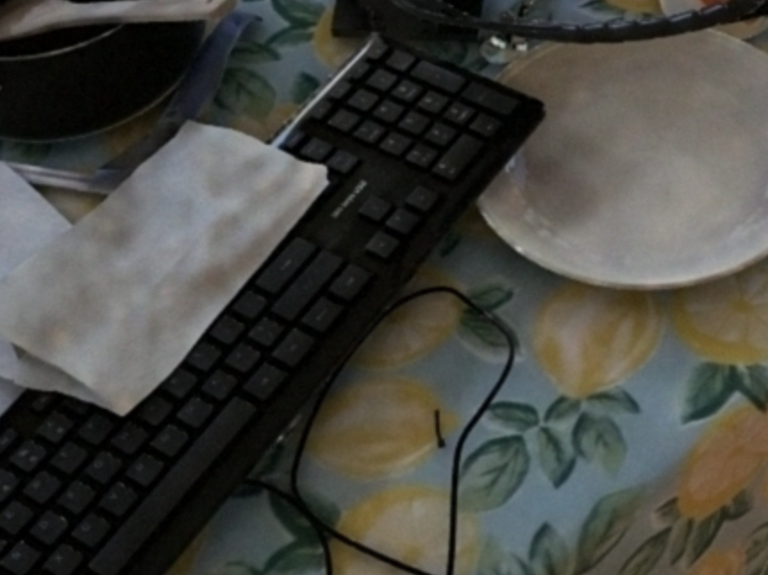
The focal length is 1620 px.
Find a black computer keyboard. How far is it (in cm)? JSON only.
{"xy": [79, 545], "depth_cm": 79.4}
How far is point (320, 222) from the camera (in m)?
0.93
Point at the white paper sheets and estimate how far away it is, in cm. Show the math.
Location: (179, 275)
Opposite edges: (18, 385), (285, 152)
Size in pixels = sqrt((285 - 18)**2 + (385 - 152)**2) = 354 px
True size ~ 19.3 cm
Distance from the camera = focal length * true size / size in pixels = 1620 * 19.3 / 354 = 88.3 cm
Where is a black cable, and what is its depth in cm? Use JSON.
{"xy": [309, 515], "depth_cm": 83.0}
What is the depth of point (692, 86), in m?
1.04
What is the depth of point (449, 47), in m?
1.09
